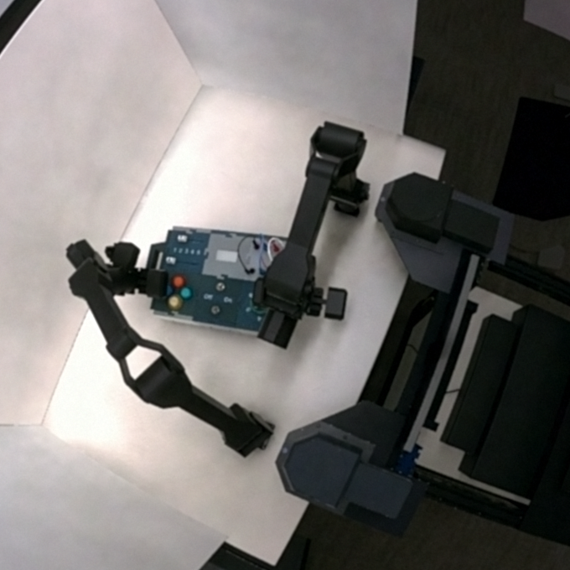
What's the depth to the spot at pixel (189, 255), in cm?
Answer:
97.8
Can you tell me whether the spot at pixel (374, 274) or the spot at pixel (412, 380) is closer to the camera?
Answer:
spot at pixel (412, 380)
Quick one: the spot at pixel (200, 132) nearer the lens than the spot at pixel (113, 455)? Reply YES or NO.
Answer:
NO
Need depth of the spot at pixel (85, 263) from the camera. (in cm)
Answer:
72.4
